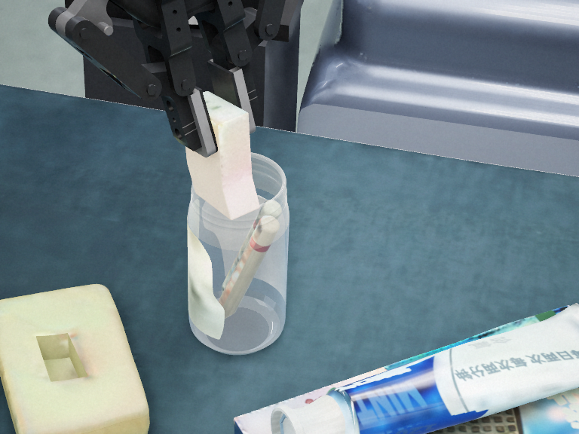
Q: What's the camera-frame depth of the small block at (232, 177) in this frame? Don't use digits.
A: thirty-four inches
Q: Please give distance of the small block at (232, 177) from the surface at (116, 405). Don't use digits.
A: six inches
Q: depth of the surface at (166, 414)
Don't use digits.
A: thirty-eight inches
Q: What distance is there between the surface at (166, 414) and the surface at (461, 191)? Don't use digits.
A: eleven inches
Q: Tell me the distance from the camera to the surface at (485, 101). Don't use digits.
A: fifty inches
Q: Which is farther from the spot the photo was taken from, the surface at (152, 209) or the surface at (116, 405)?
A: the surface at (152, 209)
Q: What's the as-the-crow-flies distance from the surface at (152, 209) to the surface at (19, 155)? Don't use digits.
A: four inches
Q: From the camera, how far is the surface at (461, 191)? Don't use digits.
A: forty-four inches
